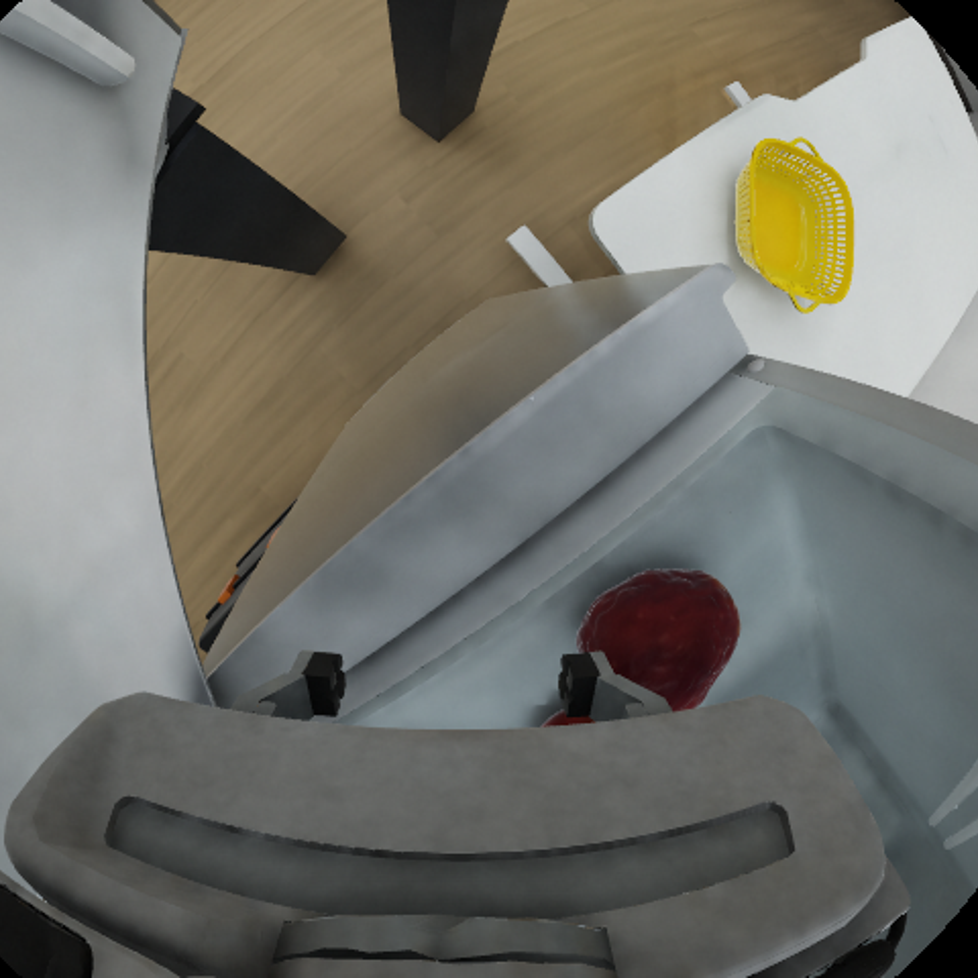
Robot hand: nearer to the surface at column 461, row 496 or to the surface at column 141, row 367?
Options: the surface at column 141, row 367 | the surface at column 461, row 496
the surface at column 461, row 496
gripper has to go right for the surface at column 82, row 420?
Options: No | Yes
No
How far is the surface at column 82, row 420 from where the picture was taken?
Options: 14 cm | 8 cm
14 cm
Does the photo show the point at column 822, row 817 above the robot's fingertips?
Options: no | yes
no
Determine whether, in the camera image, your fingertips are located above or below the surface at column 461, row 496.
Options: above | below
below
